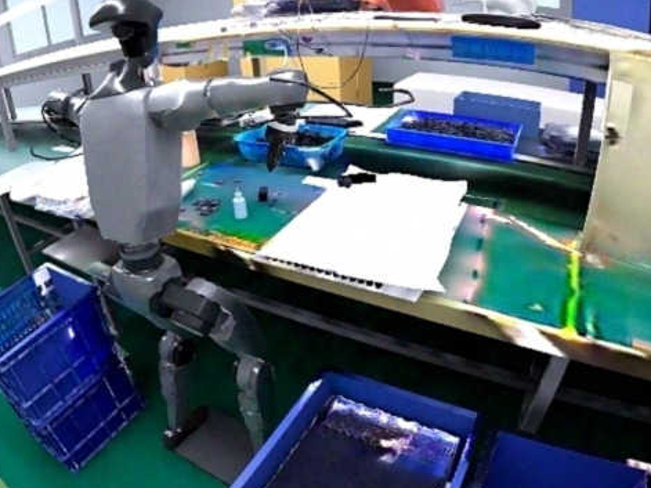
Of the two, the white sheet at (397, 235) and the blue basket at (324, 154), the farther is the blue basket.
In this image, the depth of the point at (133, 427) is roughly 1.36 m.
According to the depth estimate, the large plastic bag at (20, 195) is 1.13 m from the camera.
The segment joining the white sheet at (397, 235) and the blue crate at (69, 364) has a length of 0.99 m.
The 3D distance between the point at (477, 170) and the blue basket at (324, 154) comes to 0.44 m.
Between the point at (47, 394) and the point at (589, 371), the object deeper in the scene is the point at (589, 371).
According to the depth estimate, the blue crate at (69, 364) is 1.12 m from the camera.
